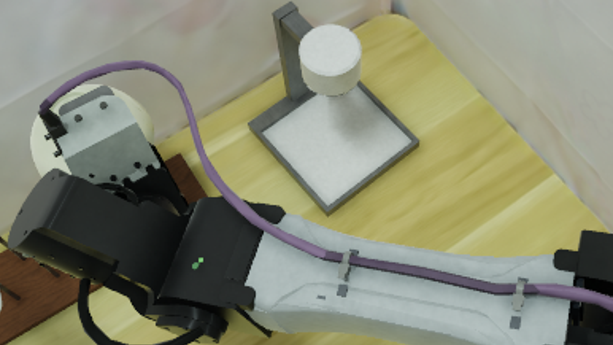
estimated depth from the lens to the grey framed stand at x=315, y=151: 91.0 centimetres.
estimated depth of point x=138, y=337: 83.3 centimetres.
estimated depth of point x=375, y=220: 87.4 centimetres.
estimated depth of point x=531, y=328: 35.9 centimetres.
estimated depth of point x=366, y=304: 39.6 centimetres.
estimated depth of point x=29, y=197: 49.6 centimetres.
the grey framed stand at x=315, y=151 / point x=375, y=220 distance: 11.6 centimetres.
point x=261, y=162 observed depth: 91.8 centimetres.
